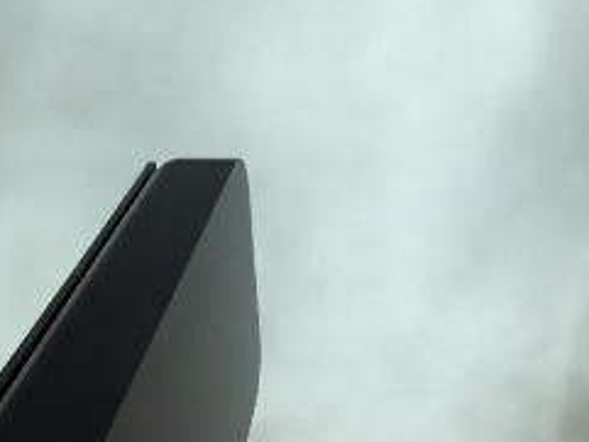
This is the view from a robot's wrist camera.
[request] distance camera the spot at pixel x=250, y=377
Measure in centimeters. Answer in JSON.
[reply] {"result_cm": 7.1}
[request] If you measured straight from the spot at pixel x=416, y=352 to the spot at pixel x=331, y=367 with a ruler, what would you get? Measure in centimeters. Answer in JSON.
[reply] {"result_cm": 1.4}
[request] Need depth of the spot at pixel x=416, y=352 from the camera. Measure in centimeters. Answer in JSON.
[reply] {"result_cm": 11.3}
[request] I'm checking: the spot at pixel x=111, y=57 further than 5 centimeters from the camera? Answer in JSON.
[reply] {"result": true}
